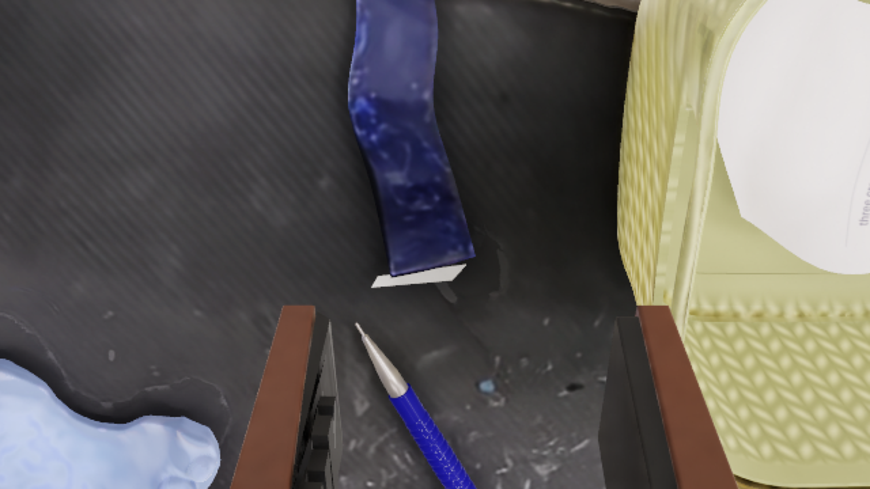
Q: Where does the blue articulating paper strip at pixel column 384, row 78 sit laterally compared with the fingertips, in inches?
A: Left by 0.7 inches
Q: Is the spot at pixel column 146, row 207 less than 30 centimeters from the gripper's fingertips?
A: Yes
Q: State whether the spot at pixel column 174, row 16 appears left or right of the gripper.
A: Left
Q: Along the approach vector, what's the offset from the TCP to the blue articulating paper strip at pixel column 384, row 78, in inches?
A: 4.7 inches
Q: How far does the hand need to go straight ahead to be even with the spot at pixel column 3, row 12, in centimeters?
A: 12.4 centimeters
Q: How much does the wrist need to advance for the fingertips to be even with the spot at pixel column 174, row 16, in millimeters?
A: 126 millimeters
